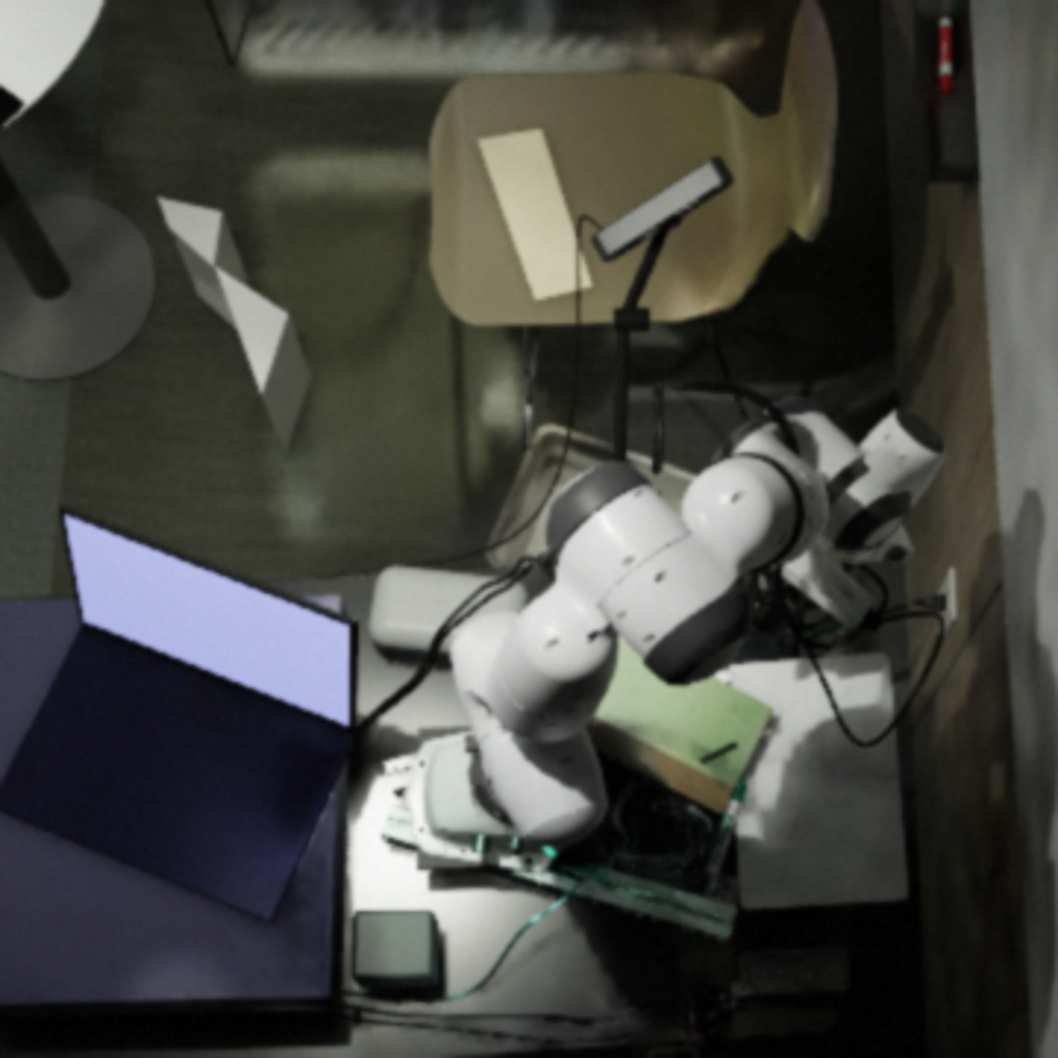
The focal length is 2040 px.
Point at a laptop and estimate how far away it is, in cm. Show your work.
Pixel: (198, 709)
Endpoints: (59, 671), (337, 780)
Span in the image = √((337 − 59)² + (780 − 671)²) = 299 px
Real span ≈ 35.6 cm
Distance = focal length × real span ÷ span in the image = 2040 × 35.6 ÷ 299 = 242.9 cm
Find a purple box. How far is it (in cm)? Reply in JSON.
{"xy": [69, 947], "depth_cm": 229.8}
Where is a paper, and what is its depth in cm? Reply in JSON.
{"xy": [548, 218], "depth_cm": 295.2}
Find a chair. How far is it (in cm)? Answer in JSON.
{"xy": [603, 180], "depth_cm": 298.3}
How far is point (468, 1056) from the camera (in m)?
2.39
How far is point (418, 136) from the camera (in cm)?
386.5
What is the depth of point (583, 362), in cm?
371.5
